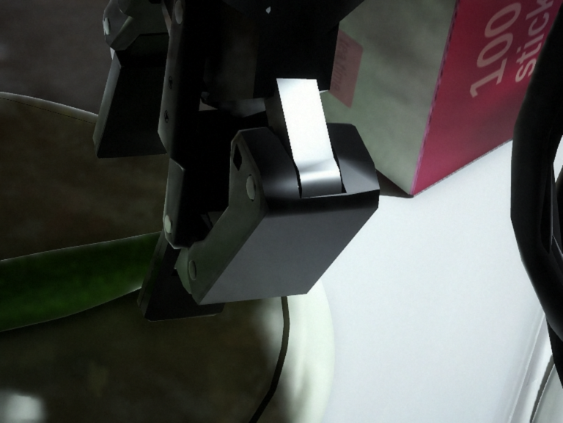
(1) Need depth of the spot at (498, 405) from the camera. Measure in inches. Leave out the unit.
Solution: 23.8
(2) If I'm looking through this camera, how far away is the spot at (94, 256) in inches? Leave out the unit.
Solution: 22.8
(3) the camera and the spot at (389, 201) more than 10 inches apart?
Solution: Yes.
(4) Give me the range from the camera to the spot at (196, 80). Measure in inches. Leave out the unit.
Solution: 19.9
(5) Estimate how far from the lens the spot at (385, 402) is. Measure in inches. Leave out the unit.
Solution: 23.2
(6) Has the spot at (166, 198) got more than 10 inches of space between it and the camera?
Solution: Yes.
